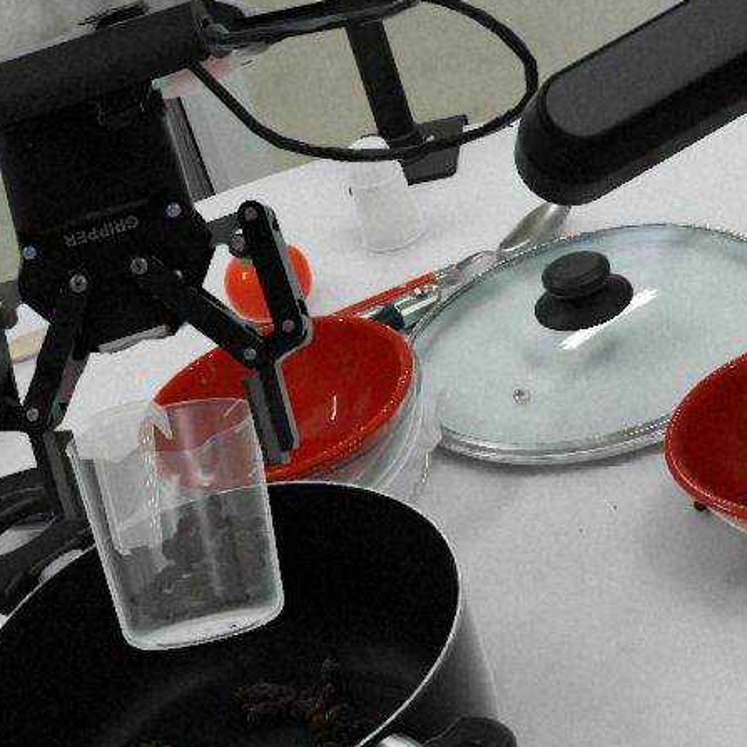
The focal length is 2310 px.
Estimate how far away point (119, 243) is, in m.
0.949
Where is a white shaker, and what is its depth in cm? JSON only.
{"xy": [376, 182], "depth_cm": 153.2}
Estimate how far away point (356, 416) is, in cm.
135.2
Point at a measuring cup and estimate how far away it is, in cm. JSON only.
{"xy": [211, 562], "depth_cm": 91.3}
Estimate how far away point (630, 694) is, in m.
1.119
